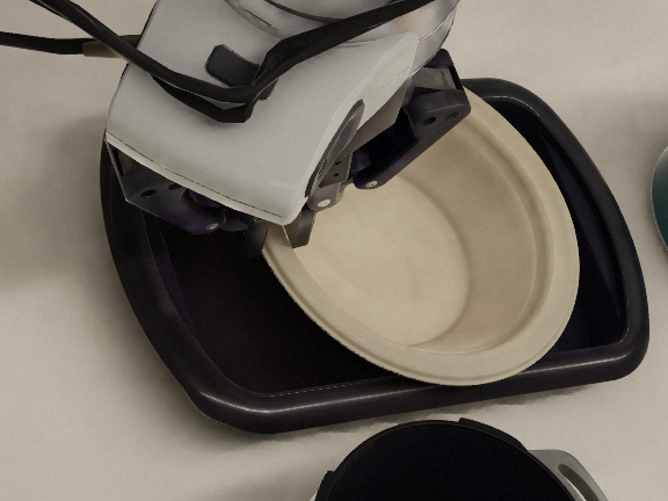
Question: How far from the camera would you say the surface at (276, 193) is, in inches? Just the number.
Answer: 23.0

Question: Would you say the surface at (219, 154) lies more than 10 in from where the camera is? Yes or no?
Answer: yes

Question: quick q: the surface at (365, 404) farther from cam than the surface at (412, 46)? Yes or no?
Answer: yes

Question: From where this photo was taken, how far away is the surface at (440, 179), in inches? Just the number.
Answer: 35.2

